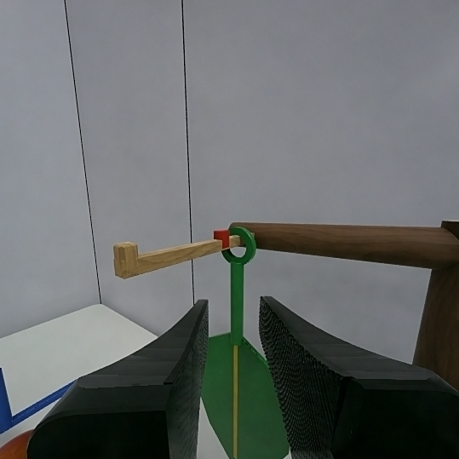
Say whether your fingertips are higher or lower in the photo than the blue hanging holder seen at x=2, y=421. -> higher
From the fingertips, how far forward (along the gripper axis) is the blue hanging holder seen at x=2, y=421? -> 3.0 centimetres
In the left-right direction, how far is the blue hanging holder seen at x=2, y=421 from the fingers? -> left 19.0 centimetres
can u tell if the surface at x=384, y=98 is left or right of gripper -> right
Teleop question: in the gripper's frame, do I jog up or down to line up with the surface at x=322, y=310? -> down
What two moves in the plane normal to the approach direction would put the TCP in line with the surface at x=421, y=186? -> right 17.4 centimetres, then up 7.6 centimetres
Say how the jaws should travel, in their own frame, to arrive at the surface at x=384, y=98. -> right 14.6 centimetres, then up 15.8 centimetres, then forward 10.1 centimetres
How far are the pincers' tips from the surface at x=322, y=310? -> 17.8 centimetres
